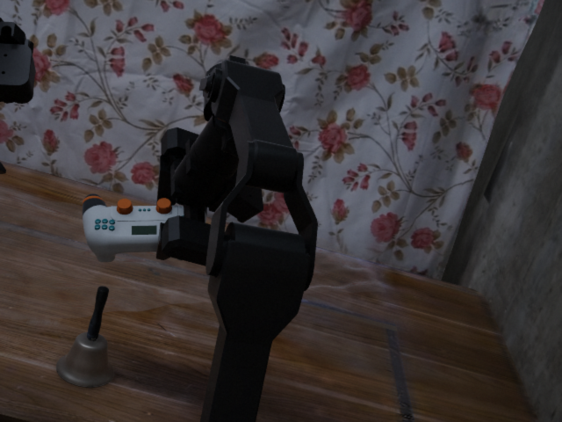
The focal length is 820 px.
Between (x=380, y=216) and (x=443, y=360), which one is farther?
(x=380, y=216)

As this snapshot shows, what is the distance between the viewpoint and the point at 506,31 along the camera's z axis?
1581mm

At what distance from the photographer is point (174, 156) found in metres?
0.991

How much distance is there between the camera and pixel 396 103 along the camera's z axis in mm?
1604

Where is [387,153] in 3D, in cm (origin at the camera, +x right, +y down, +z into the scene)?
(21.3, -11.5, 162.9)

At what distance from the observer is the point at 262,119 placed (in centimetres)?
74.8

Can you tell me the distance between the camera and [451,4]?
1.539 metres

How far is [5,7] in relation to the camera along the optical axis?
1.526 m

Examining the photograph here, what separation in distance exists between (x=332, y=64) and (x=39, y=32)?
55.7 cm

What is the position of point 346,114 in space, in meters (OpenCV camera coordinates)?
(0.130, -0.191, 1.626)

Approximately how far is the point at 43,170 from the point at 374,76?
0.685 m

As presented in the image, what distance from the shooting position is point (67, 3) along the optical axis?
4.988ft

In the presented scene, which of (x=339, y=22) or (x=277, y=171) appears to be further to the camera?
(x=339, y=22)

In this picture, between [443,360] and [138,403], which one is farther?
[443,360]

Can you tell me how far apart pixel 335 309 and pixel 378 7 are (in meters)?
0.577

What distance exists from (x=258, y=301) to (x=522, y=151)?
3.951 ft

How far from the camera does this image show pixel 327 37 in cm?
155.7
